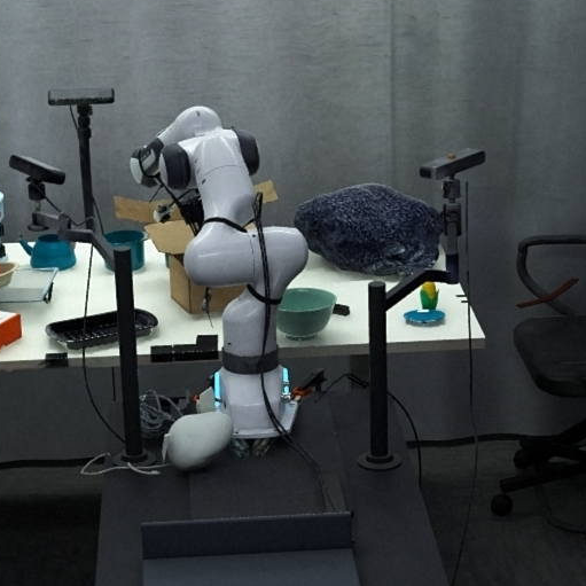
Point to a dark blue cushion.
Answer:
[388,239]

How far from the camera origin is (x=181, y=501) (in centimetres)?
362.6

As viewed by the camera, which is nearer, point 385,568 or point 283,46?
point 385,568

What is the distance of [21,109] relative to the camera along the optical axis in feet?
17.203

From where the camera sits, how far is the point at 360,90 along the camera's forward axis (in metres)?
5.292

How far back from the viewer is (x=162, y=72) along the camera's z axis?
5.239 m

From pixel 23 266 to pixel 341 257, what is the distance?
834 millimetres

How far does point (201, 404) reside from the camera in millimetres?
3771

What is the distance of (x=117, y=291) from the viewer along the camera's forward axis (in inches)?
145.16

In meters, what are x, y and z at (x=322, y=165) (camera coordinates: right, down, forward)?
(0.084, -0.359, 5.351)

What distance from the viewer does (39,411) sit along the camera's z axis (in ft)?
18.153

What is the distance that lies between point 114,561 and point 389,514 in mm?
529

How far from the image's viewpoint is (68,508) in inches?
209.20

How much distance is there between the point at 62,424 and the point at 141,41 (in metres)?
1.158

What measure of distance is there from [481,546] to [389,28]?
1.438 m

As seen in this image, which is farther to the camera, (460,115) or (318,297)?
(460,115)

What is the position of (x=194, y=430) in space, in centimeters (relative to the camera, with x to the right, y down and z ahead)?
(-19.3, 26.9, 371.0)
